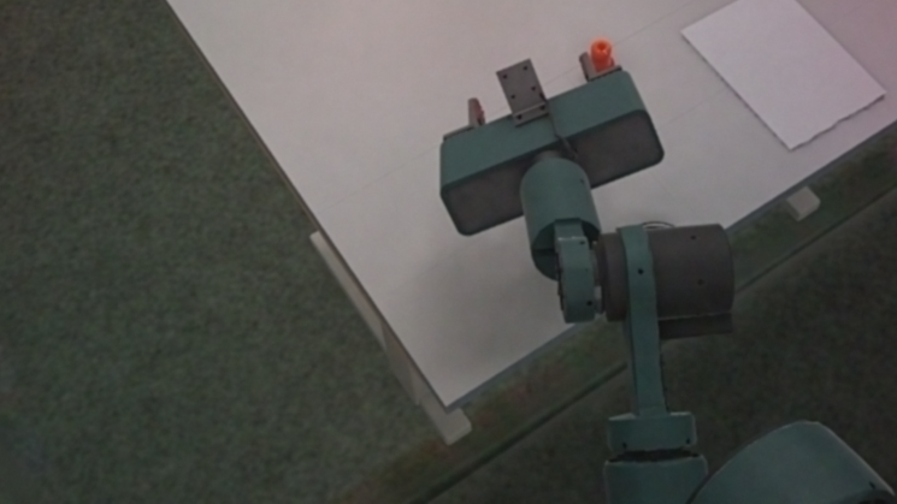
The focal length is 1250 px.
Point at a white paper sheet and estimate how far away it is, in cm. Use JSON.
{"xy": [748, 51], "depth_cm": 108.5}
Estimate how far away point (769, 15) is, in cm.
110.3
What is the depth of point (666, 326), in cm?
73.1
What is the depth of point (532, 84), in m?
0.91
